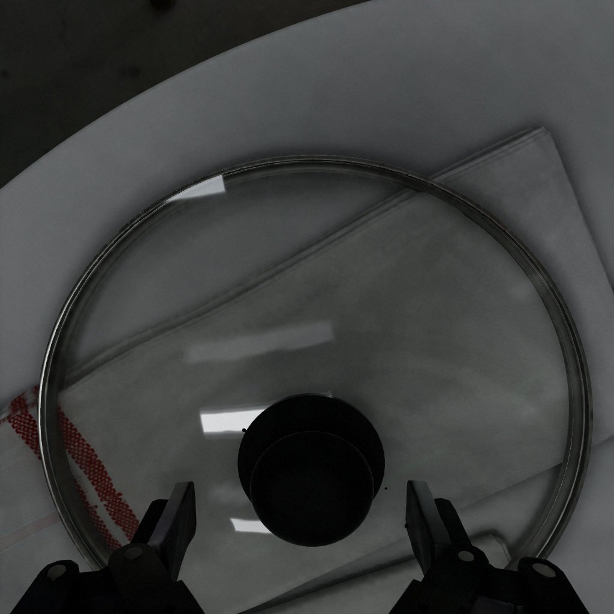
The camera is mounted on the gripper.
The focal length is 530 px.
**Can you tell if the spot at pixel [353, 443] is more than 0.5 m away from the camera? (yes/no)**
No.

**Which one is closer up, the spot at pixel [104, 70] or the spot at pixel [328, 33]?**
The spot at pixel [328, 33].

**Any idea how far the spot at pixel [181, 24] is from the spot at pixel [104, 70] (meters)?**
Around 0.149 m.

